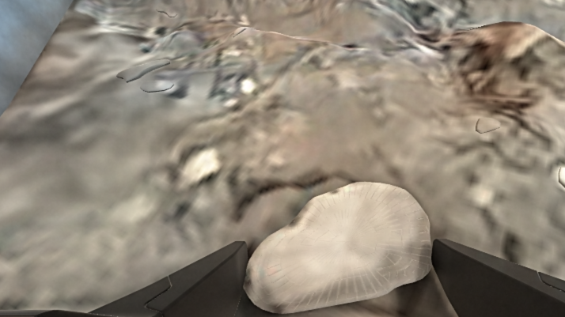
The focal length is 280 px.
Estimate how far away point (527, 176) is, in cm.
12.2
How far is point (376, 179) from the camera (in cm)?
13.9
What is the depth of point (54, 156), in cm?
14.0
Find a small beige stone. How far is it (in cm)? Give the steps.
Location: (345, 228)
Edge pixels: (248, 261), (429, 228)
Size in the image = sqrt((429 - 248)^2 + (261 - 228)^2) = 184 px
Real size ≈ 7.4 cm
Distance = focal length * real size / size in the image = 280 * 7.4 / 184 = 11.3 cm
